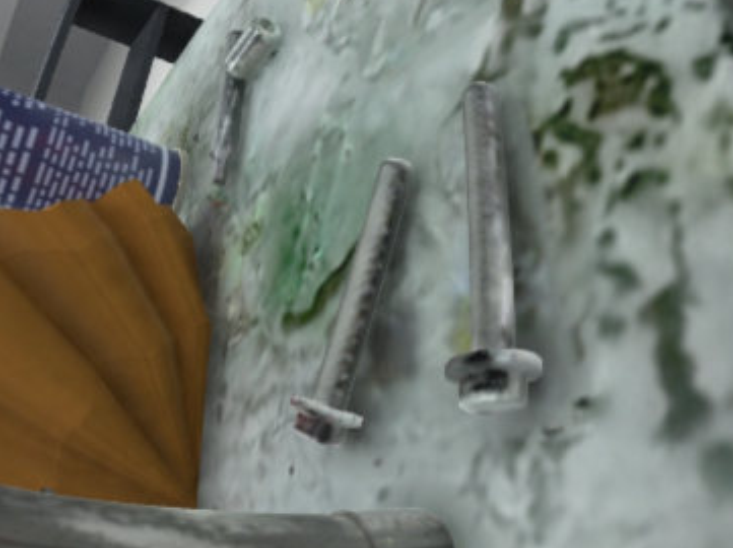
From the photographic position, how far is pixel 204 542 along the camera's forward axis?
79 millimetres

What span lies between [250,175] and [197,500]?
0.379 ft

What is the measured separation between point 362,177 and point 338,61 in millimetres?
51

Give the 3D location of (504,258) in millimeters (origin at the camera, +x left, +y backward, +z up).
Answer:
(-24, -108, 2)

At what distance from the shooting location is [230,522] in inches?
3.35

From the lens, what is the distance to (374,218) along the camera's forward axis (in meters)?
0.14

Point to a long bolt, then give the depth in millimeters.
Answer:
(374,244), 139 millimeters

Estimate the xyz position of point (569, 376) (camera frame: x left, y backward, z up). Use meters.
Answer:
(-0.033, -0.100, -0.017)

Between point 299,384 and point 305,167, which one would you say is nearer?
point 299,384

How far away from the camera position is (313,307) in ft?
0.55

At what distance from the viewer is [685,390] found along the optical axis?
0.08 metres

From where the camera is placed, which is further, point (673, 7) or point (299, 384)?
point (299, 384)

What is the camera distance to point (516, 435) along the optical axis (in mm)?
105

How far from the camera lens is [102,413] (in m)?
0.16

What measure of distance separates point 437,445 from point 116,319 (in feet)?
0.36

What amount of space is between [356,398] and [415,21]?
10.0 centimetres

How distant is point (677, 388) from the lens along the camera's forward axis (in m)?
0.08
